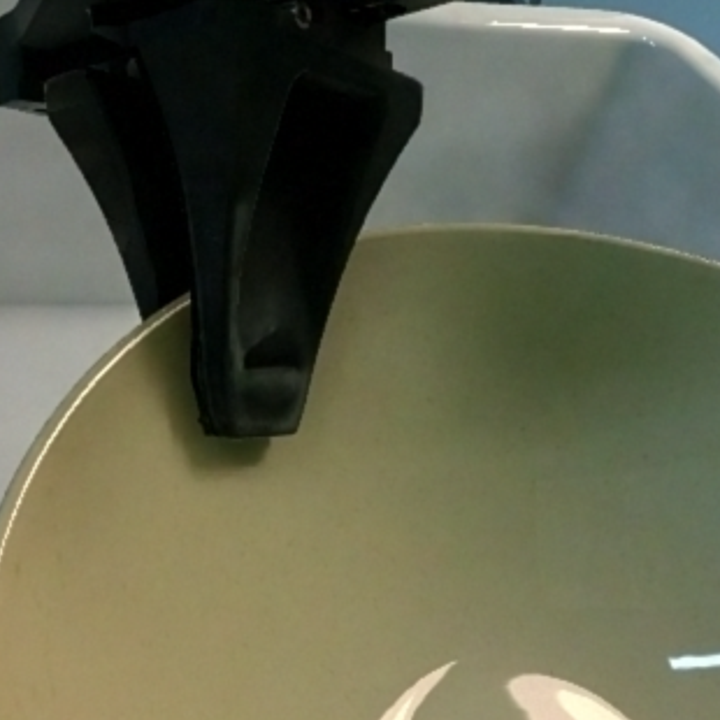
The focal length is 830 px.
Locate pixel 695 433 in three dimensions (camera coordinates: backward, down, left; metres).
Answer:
(-0.215, 0.020, -0.083)

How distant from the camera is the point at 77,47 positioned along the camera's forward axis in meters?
0.197

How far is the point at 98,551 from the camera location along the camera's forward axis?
0.133 metres

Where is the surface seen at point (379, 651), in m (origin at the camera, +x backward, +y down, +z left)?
(-0.187, 0.069, -0.004)

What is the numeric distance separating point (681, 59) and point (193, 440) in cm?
33.3

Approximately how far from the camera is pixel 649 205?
0.413 m

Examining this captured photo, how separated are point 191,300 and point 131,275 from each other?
18 millimetres

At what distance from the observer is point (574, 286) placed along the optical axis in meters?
0.214

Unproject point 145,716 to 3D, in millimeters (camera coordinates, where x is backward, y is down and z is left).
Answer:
(-129, 60, 36)

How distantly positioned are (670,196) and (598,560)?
0.779 feet

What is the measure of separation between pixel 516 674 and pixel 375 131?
5.02 inches

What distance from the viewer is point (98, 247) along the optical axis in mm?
401

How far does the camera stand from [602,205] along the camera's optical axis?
447mm

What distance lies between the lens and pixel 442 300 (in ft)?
0.675

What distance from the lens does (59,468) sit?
12.9 centimetres

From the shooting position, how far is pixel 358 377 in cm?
19.7

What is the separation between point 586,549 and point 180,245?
126 mm
